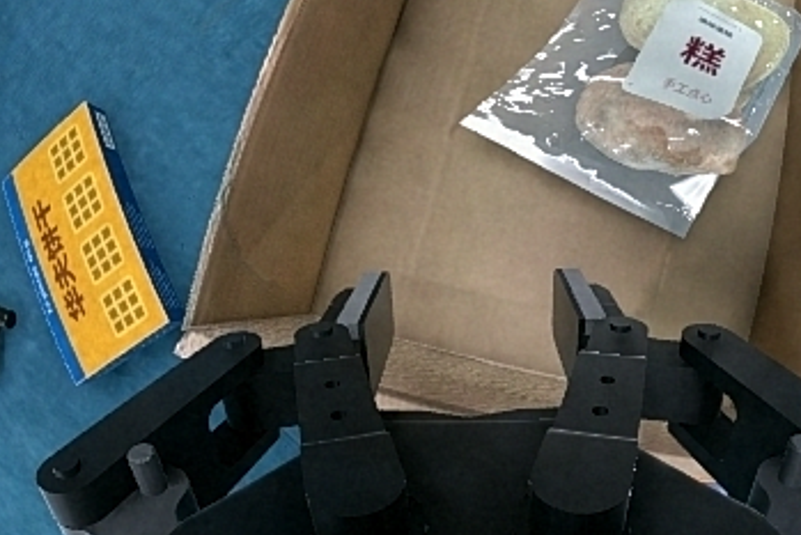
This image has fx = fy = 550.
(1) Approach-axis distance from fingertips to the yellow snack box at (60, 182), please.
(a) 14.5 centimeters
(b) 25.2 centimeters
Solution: a
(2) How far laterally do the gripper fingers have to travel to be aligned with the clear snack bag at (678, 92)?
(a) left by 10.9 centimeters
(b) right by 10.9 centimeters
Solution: b
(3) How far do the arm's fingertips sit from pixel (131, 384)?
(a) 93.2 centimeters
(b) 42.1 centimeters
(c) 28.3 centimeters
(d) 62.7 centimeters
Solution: c
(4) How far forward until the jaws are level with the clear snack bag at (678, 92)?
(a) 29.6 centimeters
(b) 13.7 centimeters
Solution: b
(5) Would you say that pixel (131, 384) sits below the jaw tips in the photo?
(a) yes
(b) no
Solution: a
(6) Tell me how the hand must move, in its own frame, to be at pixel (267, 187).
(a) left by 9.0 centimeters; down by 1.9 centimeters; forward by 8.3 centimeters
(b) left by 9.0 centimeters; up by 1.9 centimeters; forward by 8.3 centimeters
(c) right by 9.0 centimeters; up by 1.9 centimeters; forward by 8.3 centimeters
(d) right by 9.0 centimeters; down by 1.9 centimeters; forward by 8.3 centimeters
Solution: b
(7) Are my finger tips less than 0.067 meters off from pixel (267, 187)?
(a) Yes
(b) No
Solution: b
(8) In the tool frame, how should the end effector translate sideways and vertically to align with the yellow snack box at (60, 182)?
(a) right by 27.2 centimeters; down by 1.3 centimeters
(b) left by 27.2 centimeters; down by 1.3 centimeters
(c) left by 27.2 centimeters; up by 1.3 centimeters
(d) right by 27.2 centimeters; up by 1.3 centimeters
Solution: c
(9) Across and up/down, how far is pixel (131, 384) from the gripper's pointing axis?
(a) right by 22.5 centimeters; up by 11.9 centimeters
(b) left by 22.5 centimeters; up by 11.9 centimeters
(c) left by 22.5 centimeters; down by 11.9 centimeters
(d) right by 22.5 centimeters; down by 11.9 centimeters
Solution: c
